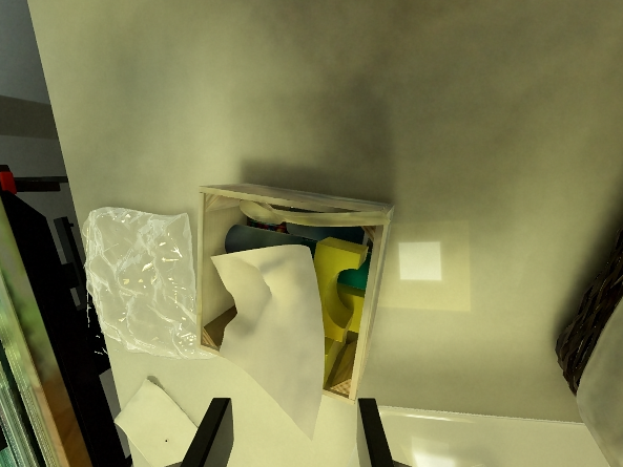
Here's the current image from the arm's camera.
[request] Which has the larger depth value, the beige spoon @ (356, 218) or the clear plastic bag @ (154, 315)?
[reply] clear plastic bag
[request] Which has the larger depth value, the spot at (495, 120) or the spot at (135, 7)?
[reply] spot at (135, 7)
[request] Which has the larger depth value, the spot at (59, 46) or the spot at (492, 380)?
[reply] spot at (59, 46)
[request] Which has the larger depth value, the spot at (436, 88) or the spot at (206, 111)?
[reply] spot at (206, 111)
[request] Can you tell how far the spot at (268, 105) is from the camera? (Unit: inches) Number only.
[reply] 9.6
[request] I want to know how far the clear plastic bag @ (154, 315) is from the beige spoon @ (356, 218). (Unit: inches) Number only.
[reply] 9.7
